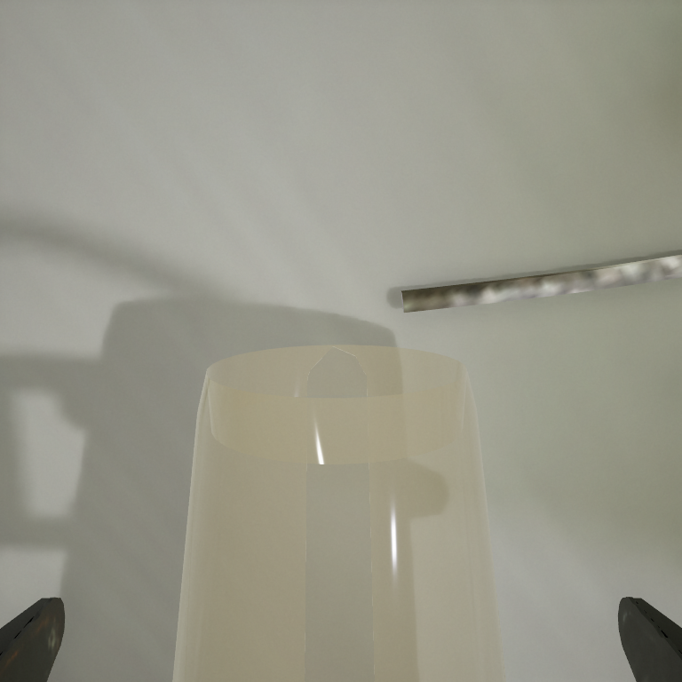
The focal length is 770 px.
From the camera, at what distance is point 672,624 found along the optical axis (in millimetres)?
103

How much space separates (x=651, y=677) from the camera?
0.339ft

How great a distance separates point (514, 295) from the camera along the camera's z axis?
0.129m

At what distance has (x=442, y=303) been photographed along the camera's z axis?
13.0 centimetres

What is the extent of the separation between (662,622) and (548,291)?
5.3cm

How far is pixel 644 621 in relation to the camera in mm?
106

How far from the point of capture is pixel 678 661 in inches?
3.74

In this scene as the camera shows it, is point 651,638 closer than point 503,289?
Yes

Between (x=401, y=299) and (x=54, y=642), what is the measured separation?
7.6 centimetres

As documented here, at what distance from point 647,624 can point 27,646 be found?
0.083 m

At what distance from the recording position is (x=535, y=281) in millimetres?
129

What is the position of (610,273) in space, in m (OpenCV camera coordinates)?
(0.045, -0.011, 0.128)

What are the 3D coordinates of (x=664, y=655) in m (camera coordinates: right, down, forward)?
(0.041, 0.040, 0.099)

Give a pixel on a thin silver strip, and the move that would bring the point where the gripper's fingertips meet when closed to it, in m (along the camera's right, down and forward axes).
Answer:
[436,301], offset (0.016, -0.045, 0.009)

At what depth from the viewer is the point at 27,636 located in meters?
0.102

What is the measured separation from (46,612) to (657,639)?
8.3 cm

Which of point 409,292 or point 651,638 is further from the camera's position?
point 409,292
